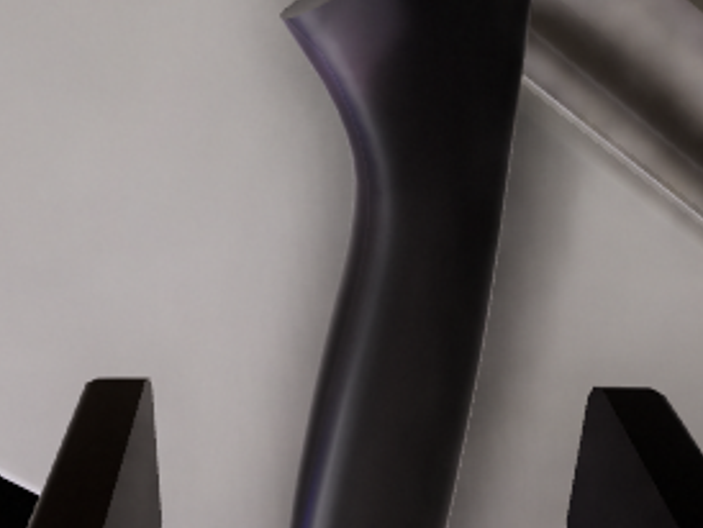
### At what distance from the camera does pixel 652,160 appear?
Its depth is about 0.138 metres.

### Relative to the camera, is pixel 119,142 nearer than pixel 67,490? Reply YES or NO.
NO

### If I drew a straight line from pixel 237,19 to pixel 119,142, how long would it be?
I'd say 0.023 metres.

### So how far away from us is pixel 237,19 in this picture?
It's roughly 0.107 metres from the lens.

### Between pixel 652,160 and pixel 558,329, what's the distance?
They're about 0.032 metres apart.

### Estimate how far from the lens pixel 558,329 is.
That's 0.130 metres.

